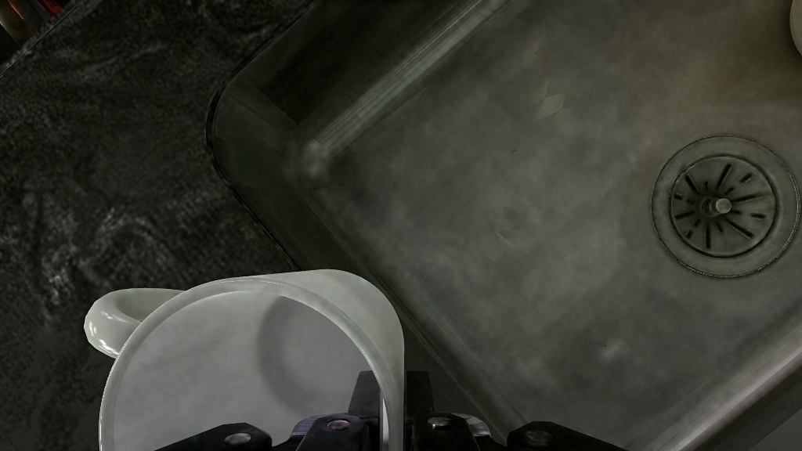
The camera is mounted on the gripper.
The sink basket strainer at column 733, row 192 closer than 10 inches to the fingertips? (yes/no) No.
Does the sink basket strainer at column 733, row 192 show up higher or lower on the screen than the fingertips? Higher.
